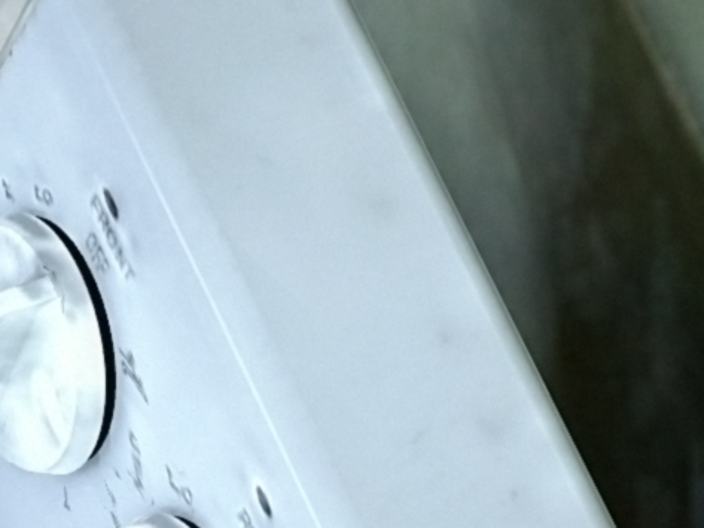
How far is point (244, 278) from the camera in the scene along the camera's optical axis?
1155mm

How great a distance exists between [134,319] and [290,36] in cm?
6.4

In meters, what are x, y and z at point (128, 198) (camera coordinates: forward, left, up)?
(1.175, 0.044, 0.013)

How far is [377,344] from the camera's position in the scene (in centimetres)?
114.9

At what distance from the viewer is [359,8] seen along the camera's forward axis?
1.52 metres

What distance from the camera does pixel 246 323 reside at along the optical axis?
1.15m

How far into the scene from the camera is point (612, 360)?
1415mm

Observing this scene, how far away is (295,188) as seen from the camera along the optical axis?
1163 mm

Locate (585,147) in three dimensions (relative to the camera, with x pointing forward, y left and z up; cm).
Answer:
(136.8, -5.3, 2.7)

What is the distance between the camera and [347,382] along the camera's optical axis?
1146mm

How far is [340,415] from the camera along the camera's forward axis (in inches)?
44.99

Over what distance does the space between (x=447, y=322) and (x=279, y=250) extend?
0.04 metres

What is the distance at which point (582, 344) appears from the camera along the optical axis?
1.44 meters

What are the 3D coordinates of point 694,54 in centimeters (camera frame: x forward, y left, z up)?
(125.9, -7.2, 4.4)

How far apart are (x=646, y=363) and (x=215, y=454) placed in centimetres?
24.2

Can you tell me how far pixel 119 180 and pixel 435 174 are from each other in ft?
0.21

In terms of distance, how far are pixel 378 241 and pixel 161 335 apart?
4.9 cm

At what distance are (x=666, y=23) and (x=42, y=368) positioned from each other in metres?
0.16
